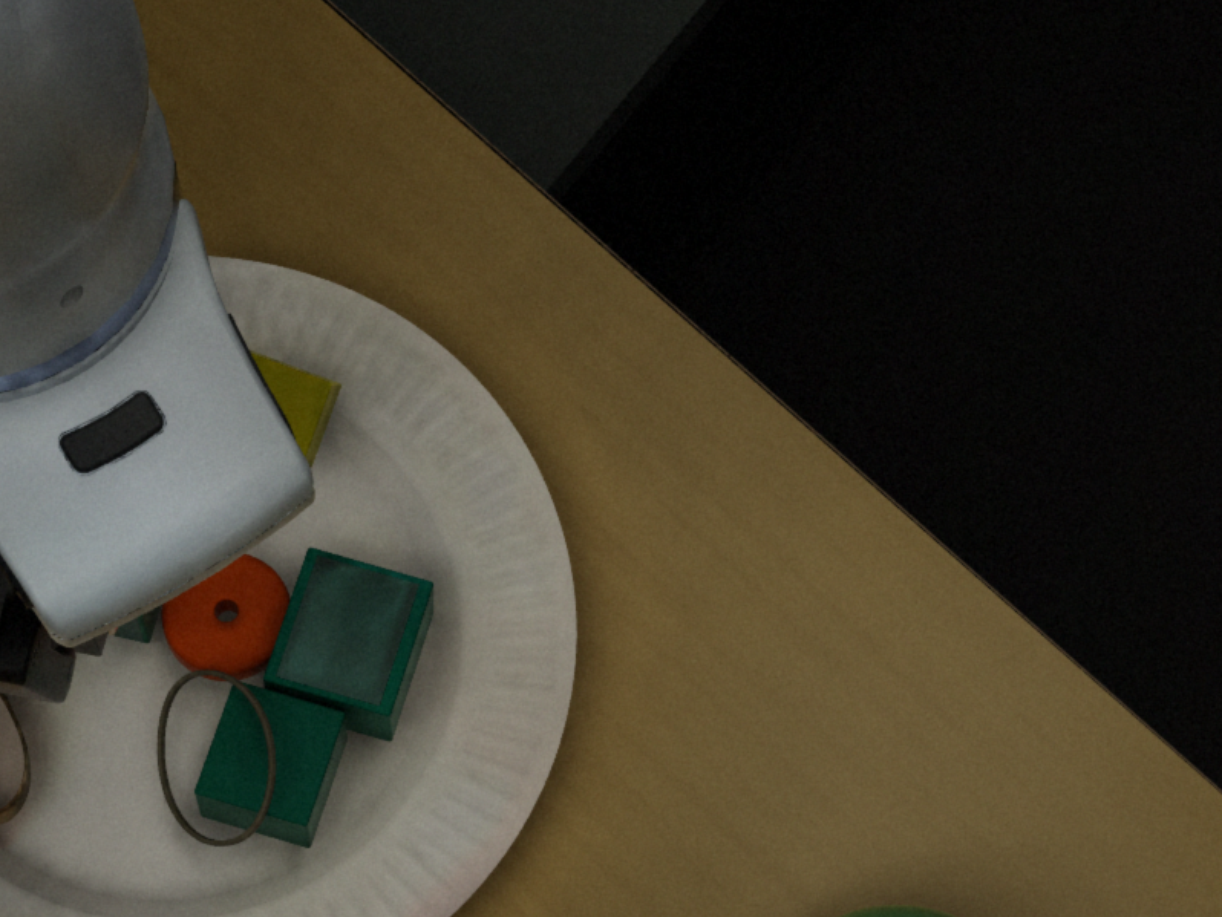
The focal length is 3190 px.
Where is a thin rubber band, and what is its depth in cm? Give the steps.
Position in the image: (179, 819)
Endpoints: (216, 670), (216, 846)
Span in the image = 846 - 670 = 176 px
Physical span: about 4.7 cm
Distance from the camera = focal length * physical span / span in the image = 3190 * 4.7 / 176 = 85.2 cm
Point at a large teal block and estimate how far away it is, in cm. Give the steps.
Position in the image: (359, 645)
Endpoints: (283, 621), (416, 664)
Span in the image = sqrt((416 - 283)^2 + (664 - 621)^2) = 140 px
Physical span: about 3.9 cm
Distance from the camera = focal length * physical span / span in the image = 3190 * 3.9 / 140 = 88.9 cm
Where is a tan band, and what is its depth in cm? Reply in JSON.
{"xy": [17, 806], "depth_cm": 86.9}
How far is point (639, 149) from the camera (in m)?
1.859
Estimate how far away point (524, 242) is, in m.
0.954
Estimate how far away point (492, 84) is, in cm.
109.5
